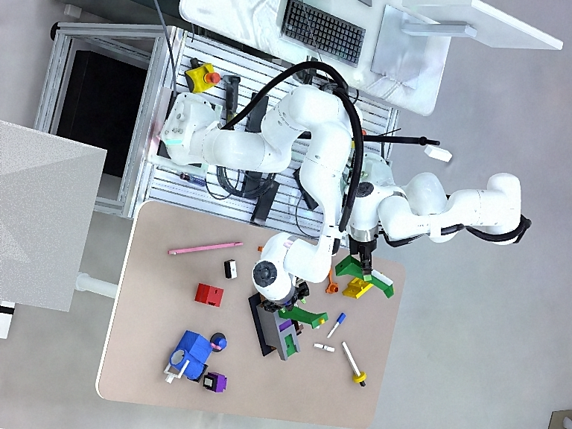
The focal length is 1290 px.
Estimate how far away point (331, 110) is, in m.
3.48
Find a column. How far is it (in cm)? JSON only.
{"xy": [351, 266], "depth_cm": 402.7}
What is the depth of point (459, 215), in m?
3.86
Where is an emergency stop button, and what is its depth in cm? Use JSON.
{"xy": [202, 79], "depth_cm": 399.3}
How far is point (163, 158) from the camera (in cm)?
398.1
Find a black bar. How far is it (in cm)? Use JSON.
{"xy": [267, 197], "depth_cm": 428.3}
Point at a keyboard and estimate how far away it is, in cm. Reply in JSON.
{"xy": [342, 38], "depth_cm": 432.5}
